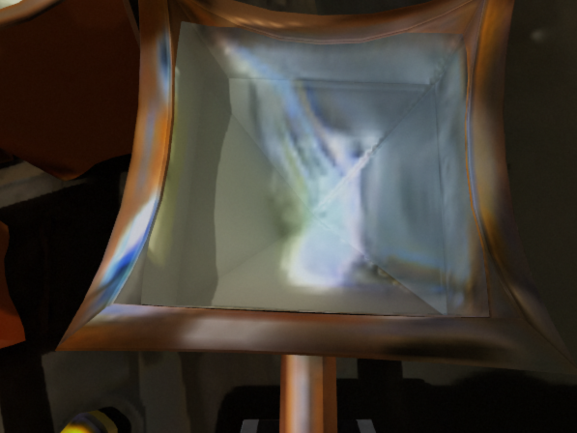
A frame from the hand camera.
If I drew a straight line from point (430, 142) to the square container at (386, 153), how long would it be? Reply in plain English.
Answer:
Around 1.4 centimetres, point to point.
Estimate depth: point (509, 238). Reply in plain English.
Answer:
Estimated at 8.8 centimetres.
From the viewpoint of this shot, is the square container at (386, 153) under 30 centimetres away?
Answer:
yes
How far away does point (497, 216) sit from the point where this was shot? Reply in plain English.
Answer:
It's roughly 9.1 centimetres from the lens.
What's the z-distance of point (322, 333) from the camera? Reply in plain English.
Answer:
Around 8.6 centimetres.
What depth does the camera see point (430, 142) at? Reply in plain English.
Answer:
11.8 centimetres from the camera.
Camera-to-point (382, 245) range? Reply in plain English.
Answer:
The camera is 11.6 centimetres from point (382, 245).
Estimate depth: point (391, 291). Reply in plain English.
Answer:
I'd say 10.7 centimetres.
